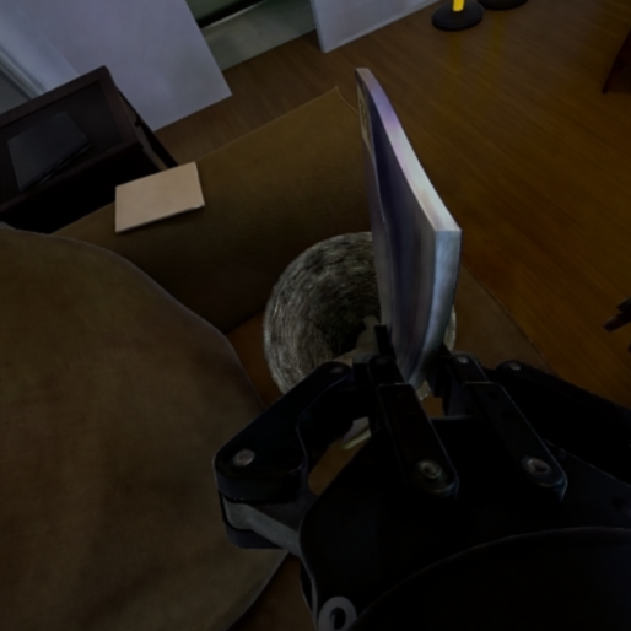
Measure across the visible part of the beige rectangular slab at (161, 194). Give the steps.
Real size ≈ 17.6 cm
Edges: (115, 209), (199, 183)
Apparent size = √((199 - 115)² + (209 - 183)²) = 88 px
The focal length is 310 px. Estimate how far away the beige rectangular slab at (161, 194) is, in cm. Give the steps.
Depth = focal length × real size / apparent size = 310 × 17.6 / 88 = 62.0 cm
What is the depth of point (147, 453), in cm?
39.1
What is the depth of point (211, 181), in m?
0.655
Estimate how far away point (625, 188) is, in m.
1.331
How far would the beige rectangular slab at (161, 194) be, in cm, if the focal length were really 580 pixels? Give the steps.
Depth = focal length × real size / apparent size = 580 × 17.6 / 88 = 116.0 cm
